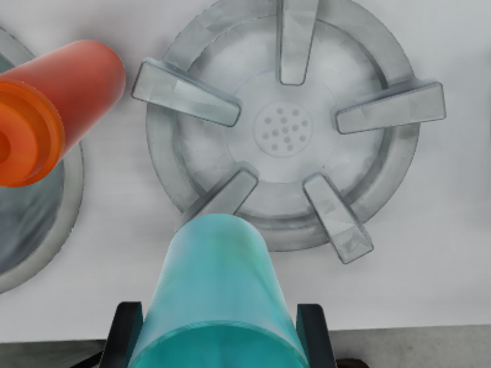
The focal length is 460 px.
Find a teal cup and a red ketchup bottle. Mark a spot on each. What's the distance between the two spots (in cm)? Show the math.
Teal cup: at (214, 350), depth ≈ 15.7 cm
Red ketchup bottle: at (69, 100), depth ≈ 15.3 cm
Gap in the image plane ≈ 9.7 cm
Depth gap = 15.7 − 15.3 = 0.4 cm
Distance = √(gap in the image plane² + depth gap²) = √(9.7² + 0.4²) = 9.7 cm
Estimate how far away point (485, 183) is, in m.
0.238
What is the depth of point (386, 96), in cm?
20.0
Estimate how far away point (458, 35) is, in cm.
21.7
